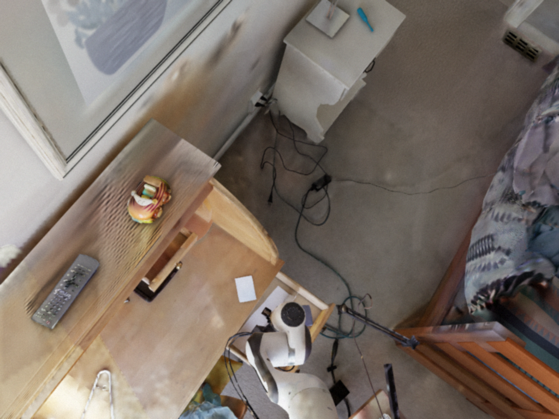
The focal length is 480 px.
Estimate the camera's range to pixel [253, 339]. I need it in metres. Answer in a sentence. It's about 1.33 m away.
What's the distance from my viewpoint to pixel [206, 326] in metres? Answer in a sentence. That's 1.62 m.
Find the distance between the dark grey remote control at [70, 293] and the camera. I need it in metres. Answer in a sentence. It's 1.17 m away.
